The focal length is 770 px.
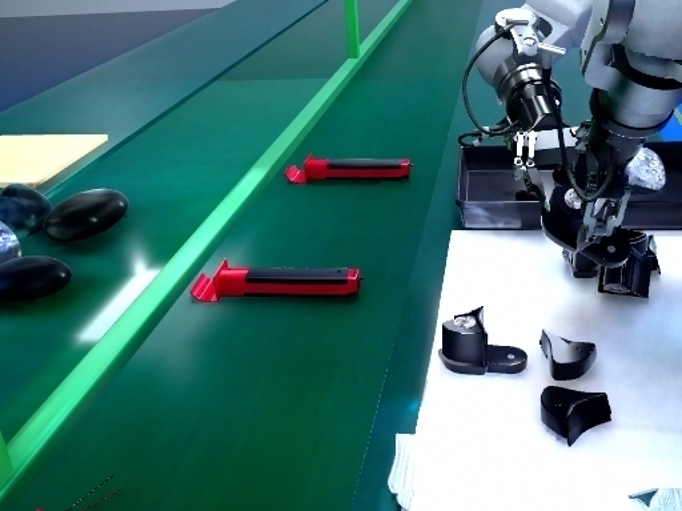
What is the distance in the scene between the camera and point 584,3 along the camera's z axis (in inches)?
39.40

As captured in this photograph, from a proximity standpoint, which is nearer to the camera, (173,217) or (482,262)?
(482,262)

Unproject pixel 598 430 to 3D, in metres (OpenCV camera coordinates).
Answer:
(0.273, 0.186, 0.816)

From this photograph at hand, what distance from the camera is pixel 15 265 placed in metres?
1.222

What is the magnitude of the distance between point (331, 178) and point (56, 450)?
875 mm

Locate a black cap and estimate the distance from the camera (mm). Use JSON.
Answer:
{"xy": [577, 418], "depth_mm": 803}

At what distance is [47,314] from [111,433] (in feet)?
1.089

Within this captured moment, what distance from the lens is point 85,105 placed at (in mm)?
2282

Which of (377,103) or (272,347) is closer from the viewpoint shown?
(272,347)

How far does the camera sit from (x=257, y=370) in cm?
99.4

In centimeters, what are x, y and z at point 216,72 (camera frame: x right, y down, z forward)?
(-41.6, -61.1, 257.0)

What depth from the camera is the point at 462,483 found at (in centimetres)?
75.9

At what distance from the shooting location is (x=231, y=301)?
1166 mm

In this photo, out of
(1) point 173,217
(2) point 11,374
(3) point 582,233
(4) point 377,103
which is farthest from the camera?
(4) point 377,103

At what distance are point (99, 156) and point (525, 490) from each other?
1395 mm

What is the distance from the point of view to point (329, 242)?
4.364 ft

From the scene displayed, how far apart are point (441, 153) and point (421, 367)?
85.4cm

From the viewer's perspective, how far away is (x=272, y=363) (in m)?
1.006
